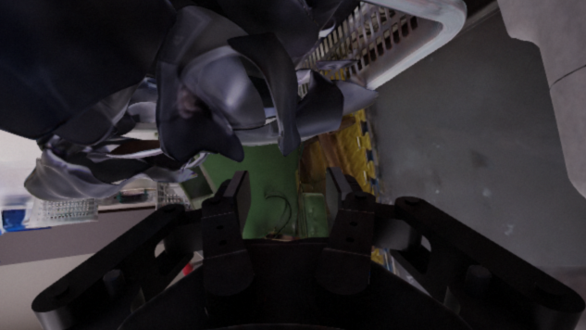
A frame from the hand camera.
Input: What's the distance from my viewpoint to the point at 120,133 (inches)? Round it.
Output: ~16 in
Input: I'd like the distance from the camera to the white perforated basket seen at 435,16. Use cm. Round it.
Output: ~28 cm
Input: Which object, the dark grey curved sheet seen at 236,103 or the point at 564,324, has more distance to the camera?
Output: the dark grey curved sheet seen at 236,103
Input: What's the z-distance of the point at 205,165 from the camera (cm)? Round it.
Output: ~69 cm
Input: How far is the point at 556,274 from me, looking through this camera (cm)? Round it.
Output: ~24 cm
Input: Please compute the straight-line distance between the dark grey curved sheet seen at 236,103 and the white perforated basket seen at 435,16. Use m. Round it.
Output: ~0.21 m
